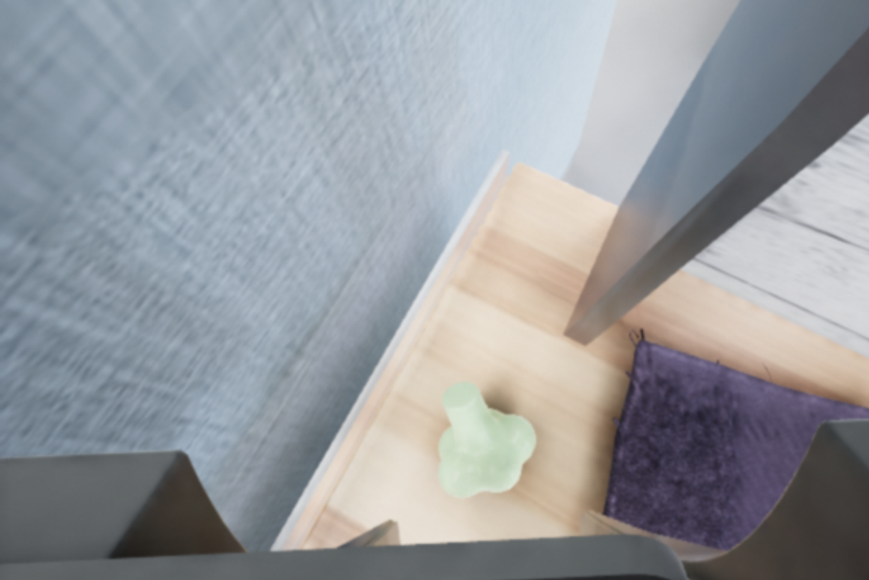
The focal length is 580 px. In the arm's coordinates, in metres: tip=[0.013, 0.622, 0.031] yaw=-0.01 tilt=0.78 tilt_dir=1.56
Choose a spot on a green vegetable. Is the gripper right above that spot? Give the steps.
Green vegetable: pixel (494, 460)
Going straight down, the gripper lands at: (486, 513)
Gap right in the picture ≈ 0.003 m
Gap up in the picture ≈ 0.017 m
Picture right, in the arm's axes = (cos(yaw), sin(yaw)) = (cos(-0.01), sin(-0.01)) = (1.000, -0.010)
Picture up, in the arm's axes = (-sin(yaw), cos(yaw)) = (0.010, 1.000)
Move = gap right * picture right + gap up * picture up = 0.003 * (1.000, -0.010) + 0.017 * (0.010, 1.000) = (0.003, 0.017) m
Target = tip + move = (0.013, 0.622) + (0.003, 0.017) = (0.016, 0.639) m
Distance to move = sqrt(0.003^2 + 0.017^2) = 0.017 m
Lined up (within 0.02 m)? 0.017 < 0.02, so yes
